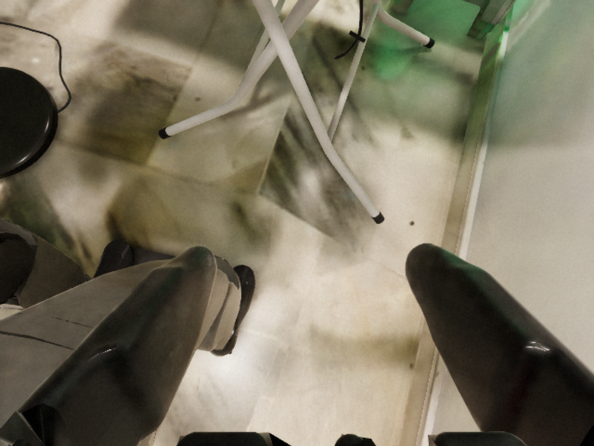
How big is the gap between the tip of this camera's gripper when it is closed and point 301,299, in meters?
0.600

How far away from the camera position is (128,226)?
27.37 inches

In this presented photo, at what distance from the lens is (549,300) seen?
16.62 inches

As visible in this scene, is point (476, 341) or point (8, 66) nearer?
point (476, 341)

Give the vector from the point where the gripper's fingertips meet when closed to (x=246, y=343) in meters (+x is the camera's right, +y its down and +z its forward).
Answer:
(-0.123, 0.264, 0.546)

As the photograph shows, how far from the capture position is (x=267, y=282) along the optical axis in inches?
27.07

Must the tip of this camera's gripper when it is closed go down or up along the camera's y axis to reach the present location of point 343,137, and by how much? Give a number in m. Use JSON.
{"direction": "up", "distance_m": 0.257}

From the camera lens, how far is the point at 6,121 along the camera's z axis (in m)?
0.692

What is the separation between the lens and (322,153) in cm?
77.1

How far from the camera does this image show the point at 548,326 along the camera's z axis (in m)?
0.410

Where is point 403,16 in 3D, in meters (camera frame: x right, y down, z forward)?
(0.338, -0.656, 0.891)

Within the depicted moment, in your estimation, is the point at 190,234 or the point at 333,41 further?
the point at 333,41

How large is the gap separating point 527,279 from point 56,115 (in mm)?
1116

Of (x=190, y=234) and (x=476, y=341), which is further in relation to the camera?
(x=190, y=234)

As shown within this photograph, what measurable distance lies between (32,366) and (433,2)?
4.069 ft

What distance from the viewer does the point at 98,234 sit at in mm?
686

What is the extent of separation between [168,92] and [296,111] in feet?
1.181

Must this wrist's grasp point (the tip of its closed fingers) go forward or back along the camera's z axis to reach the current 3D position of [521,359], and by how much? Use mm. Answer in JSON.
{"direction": "back", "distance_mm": 54}

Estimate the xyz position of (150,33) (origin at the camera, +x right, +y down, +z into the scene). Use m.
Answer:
(-0.426, -0.551, 0.817)

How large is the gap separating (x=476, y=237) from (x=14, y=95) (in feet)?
3.881

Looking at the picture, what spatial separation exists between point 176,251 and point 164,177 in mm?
196

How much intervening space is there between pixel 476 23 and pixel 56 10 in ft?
4.074

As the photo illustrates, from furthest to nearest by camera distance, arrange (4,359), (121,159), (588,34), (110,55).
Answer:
(110,55)
(121,159)
(588,34)
(4,359)

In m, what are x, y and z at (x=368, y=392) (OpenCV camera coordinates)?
(0.167, 0.392, 0.649)

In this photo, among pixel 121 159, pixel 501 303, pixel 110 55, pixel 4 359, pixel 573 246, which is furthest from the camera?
pixel 110 55

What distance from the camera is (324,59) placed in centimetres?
83.6

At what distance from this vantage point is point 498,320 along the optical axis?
60 mm
